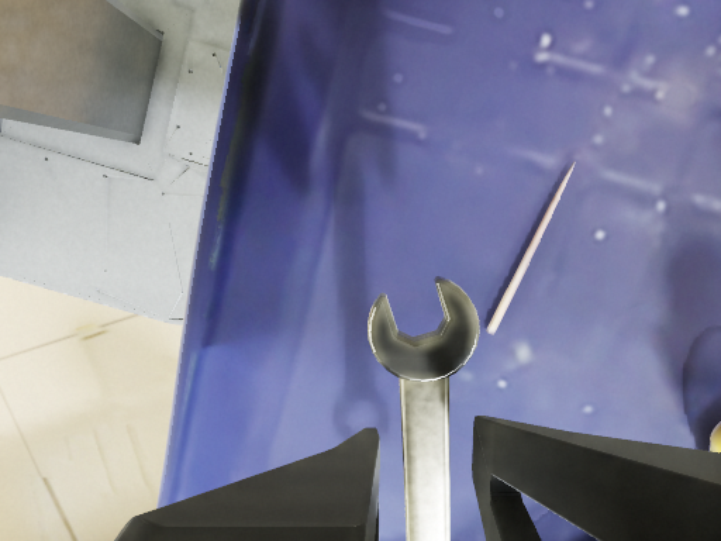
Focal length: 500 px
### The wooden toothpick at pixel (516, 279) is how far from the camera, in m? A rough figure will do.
0.15

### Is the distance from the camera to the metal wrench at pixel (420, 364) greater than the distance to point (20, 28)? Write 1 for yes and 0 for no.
0

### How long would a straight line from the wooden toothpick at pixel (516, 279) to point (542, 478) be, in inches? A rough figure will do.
3

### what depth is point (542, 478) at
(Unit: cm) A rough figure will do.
7

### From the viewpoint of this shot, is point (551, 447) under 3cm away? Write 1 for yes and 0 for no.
0

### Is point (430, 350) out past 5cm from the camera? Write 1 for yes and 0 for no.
1

